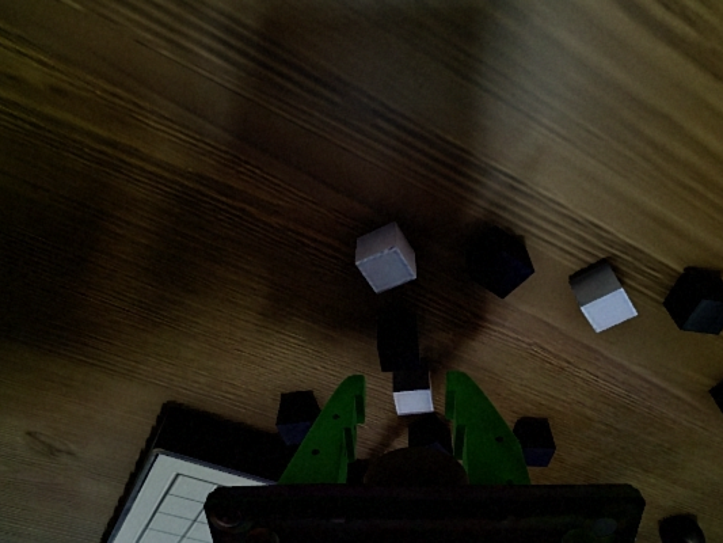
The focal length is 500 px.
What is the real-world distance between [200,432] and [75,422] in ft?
0.15

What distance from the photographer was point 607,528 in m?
0.04

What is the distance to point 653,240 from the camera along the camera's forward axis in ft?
0.40

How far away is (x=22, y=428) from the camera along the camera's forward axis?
0.584 feet

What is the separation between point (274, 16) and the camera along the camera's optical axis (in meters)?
0.10

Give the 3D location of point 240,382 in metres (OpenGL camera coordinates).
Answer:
(-0.038, -0.035, -0.159)

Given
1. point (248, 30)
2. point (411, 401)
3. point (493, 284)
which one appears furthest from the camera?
point (411, 401)

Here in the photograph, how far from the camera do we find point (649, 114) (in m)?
0.10

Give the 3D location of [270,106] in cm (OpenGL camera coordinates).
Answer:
(-1.9, 3.4, -10.5)

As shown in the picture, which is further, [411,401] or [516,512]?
[411,401]

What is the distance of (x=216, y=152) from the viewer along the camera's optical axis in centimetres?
11.2

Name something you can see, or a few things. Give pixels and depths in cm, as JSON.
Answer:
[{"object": "white cube", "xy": [611, 299], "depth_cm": 11.9}, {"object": "black cube", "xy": [682, 304], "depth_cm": 12.4}]

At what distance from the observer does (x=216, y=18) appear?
0.313ft

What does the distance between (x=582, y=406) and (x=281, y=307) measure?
0.338ft

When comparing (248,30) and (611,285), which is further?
(611,285)

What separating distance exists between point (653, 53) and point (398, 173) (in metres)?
0.06

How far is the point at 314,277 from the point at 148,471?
0.292 ft

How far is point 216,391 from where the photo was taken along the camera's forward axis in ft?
0.53
